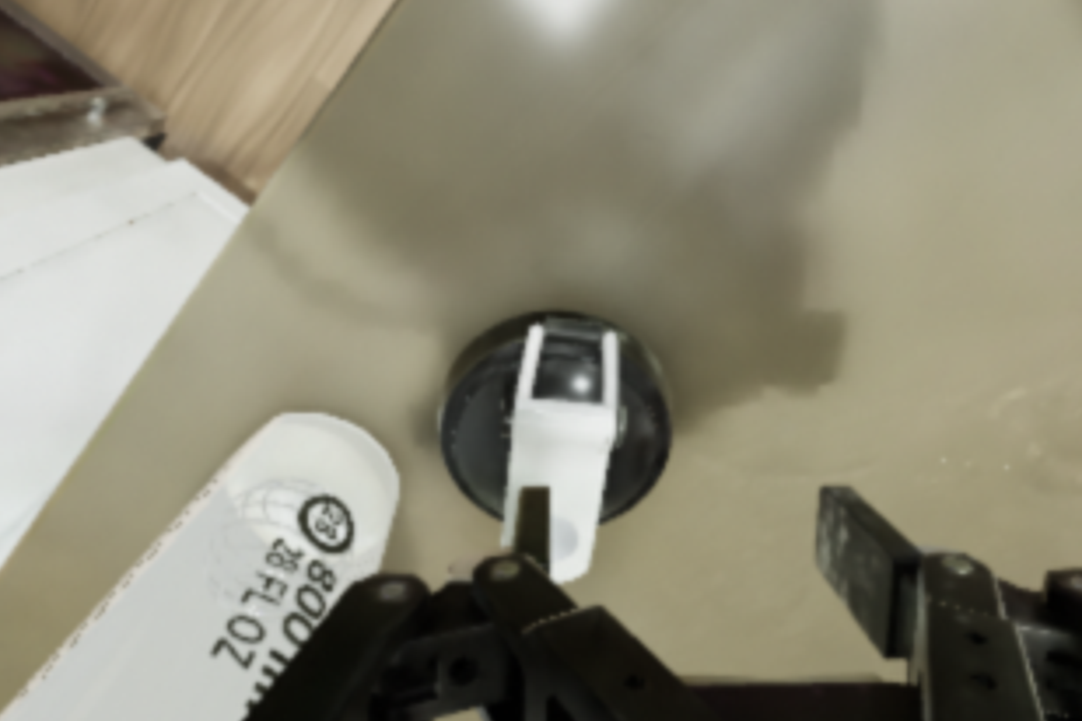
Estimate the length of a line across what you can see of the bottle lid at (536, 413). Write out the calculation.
Real span ≈ 9.4 cm
Endpoints: (462, 353), (641, 500)
Span in the image = √((641 − 462)² + (500 − 353)²) = 232 px
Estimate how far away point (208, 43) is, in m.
1.04
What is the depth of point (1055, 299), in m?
0.26
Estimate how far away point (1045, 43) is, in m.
0.22
